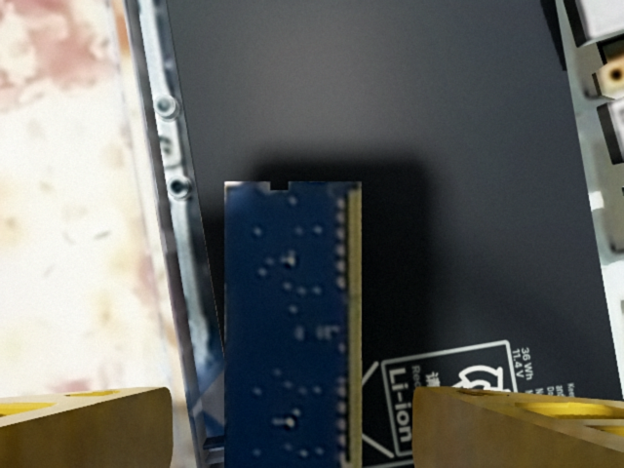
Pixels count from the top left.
what depth is the blue ram module at (x=276, y=392) at 7.6 cm
Let me know whether the point at (x=409, y=95) is farther from the camera than 4 cm. (Y/N) Y
How far off is the point at (x=609, y=67) from whoever took this picture? 7.4 cm
What is the Euclidean distance between the point at (x=262, y=88) and the blue ram module at (x=276, y=392)? 6.7 cm
distance from the point at (x=478, y=281) to the point at (x=558, y=145)? 3.5 cm
